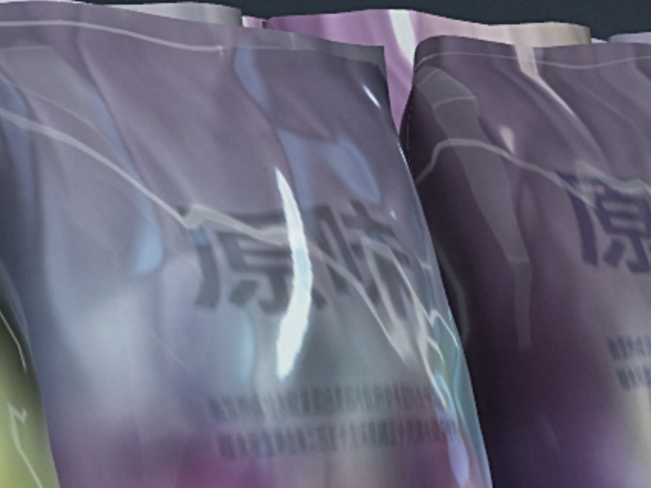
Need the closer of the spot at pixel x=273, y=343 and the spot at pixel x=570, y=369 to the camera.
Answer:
In this photo, of the spot at pixel x=273, y=343 and the spot at pixel x=570, y=369, the one closer to the camera is the spot at pixel x=273, y=343.
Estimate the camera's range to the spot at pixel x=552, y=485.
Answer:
The depth at the spot at pixel x=552, y=485 is 72.1 cm.
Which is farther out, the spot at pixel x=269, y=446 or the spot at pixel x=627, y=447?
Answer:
When the spot at pixel x=269, y=446 and the spot at pixel x=627, y=447 are compared by camera distance, the farther is the spot at pixel x=627, y=447.
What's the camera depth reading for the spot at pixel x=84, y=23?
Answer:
Seen from the camera, the spot at pixel x=84, y=23 lies at a depth of 64.6 cm.
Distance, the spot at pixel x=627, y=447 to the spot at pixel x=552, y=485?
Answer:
Going straight from the spot at pixel x=627, y=447 to the spot at pixel x=552, y=485 covers 2.6 cm.
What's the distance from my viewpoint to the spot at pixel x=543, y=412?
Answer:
The distance between the camera and the spot at pixel x=543, y=412 comes out to 72.4 cm.
